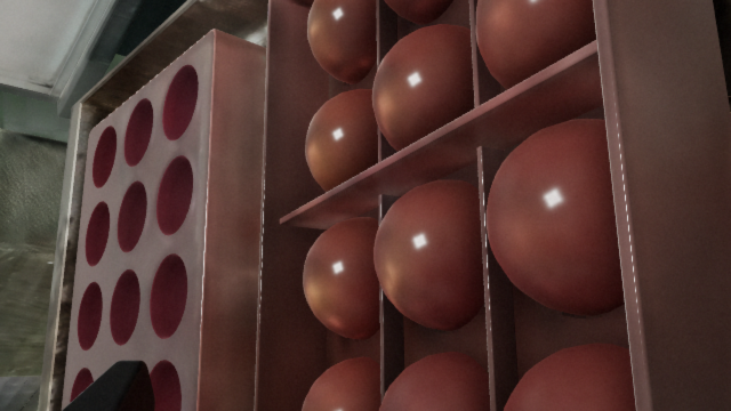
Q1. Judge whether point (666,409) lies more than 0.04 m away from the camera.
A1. yes

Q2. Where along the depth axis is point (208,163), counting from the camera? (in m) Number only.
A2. 0.232

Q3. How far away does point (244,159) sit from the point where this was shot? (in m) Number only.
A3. 0.242

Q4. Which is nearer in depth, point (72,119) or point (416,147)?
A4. point (416,147)

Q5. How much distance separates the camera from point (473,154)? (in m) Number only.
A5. 0.137

